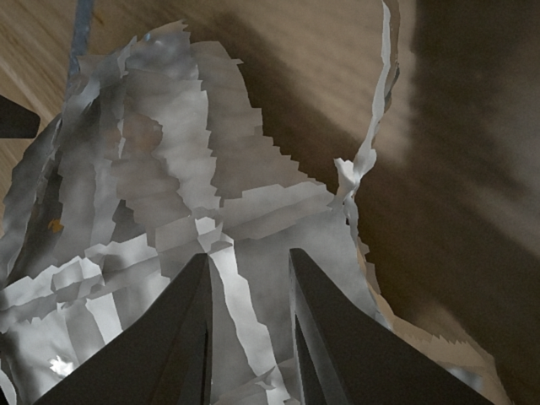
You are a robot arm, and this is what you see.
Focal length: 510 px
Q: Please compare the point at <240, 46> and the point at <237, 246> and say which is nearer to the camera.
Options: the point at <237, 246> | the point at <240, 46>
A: the point at <237, 246>
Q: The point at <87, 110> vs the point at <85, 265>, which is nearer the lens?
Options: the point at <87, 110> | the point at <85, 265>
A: the point at <85, 265>
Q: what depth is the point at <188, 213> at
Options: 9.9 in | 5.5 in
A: 5.5 in
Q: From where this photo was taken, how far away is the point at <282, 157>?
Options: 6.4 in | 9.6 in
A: 6.4 in
